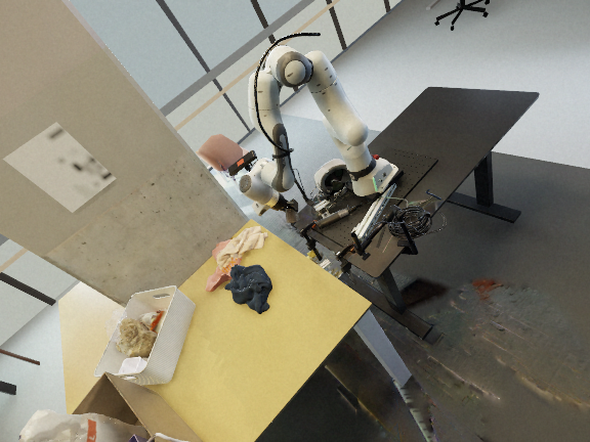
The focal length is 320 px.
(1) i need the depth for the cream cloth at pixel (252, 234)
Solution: 166 cm.
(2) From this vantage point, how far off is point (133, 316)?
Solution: 154 cm.
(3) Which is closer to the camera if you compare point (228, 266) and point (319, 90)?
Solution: Point (319, 90).
